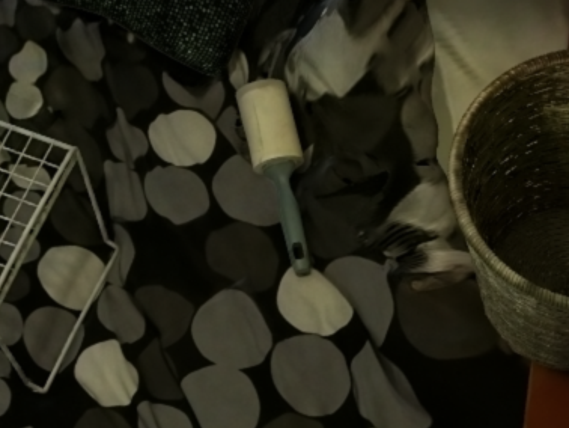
[INFO] depth at the lint roller at 265,152: 2.0 metres
[INFO] depth at the surface at 98,305: 2.0 metres
[INFO] depth at the surface at 101,136: 2.1 metres
[INFO] depth at the surface at 193,15: 2.1 metres
[INFO] depth at the surface at 351,204: 2.0 metres
[INFO] depth at the surface at 140,294: 2.0 metres
[INFO] depth of the surface at 12,398: 2.0 metres
[INFO] the surface at 196,152 distance to camera: 2.1 metres
